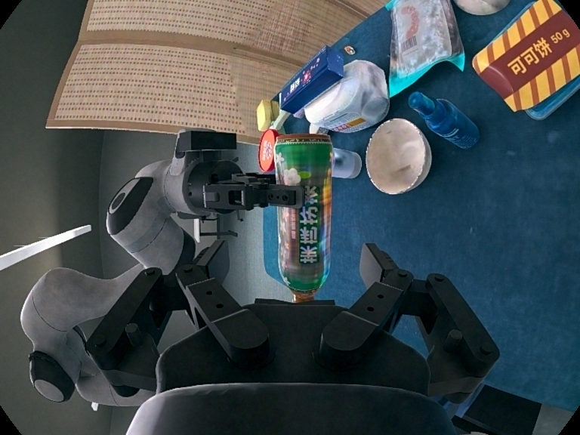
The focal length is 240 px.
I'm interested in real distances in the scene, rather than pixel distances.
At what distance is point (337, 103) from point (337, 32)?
1.140 m

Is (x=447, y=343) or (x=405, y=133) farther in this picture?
(x=405, y=133)

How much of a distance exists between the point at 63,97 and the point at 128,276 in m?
0.851

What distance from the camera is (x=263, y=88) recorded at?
0.986 m

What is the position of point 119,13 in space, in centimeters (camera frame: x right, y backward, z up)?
(-75.6, -57.8, 90.4)

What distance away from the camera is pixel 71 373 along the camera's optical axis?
249 mm

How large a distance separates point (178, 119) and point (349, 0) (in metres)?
1.149

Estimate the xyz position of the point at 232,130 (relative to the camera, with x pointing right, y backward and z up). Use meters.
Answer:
(-0.236, -0.910, 0.357)

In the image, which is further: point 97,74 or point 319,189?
point 97,74

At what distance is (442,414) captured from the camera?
0.081ft

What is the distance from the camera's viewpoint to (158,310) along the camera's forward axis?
97 mm

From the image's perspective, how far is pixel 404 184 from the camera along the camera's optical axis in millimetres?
356

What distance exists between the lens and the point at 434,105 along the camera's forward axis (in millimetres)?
195

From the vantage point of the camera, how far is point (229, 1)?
2.520ft

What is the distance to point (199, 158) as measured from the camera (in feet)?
1.034

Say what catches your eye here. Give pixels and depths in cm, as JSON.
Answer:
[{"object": "tea bottle", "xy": [303, 226], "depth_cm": 24.4}, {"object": "round bowl", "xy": [399, 162], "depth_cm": 37.2}, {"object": "dark blue long box", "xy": [297, 87], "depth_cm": 37.9}, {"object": "yellow sponge", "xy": [262, 116], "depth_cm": 78.5}]

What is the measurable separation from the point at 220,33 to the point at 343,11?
2.412ft

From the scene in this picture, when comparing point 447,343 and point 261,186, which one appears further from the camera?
point 261,186
